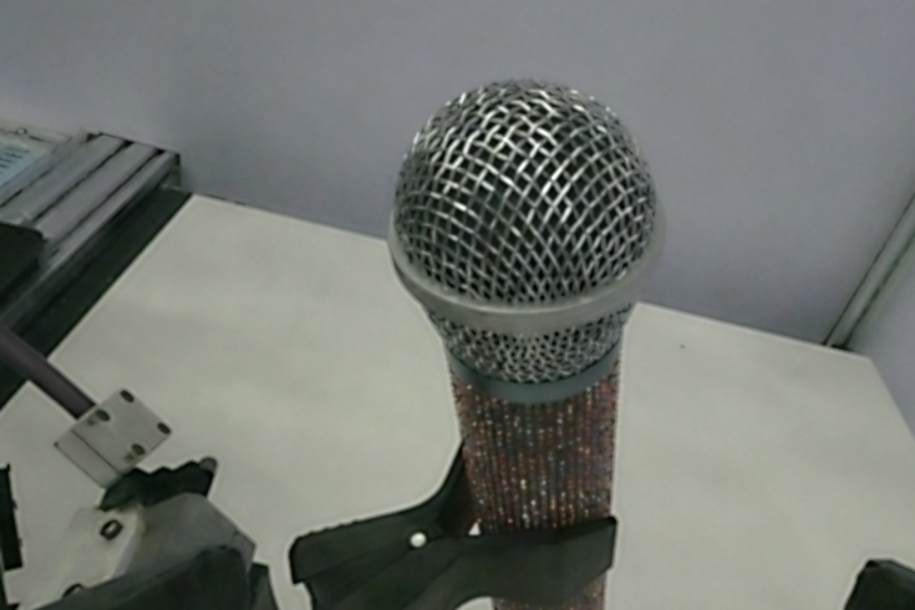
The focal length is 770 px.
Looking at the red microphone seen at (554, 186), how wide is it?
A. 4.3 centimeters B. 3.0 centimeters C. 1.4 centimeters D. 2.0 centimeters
A
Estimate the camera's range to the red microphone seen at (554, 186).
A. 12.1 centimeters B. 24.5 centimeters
A
